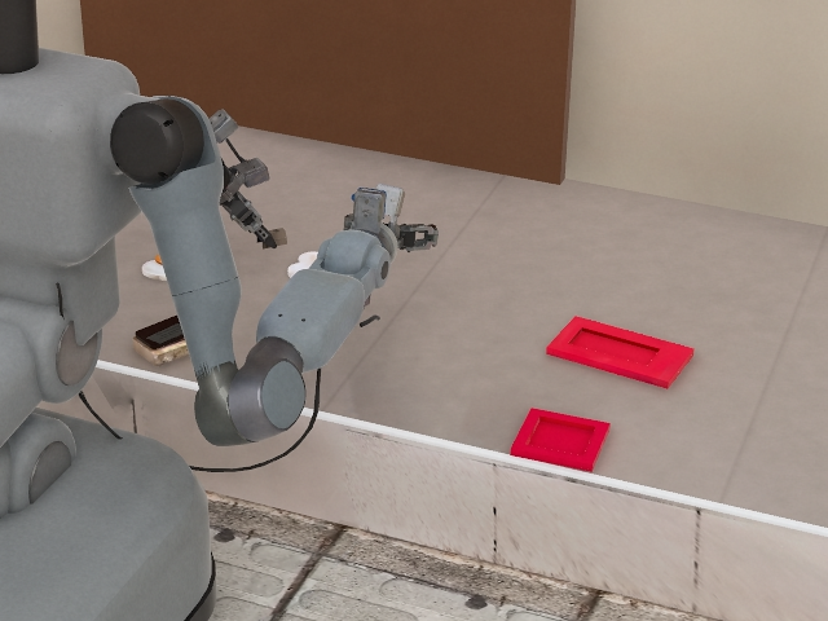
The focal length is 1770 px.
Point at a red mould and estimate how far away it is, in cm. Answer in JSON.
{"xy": [567, 446], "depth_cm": 254.1}
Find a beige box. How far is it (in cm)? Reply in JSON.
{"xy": [171, 351], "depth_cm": 272.3}
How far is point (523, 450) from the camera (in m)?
2.516
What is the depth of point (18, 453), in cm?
228.9
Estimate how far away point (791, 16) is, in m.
2.988
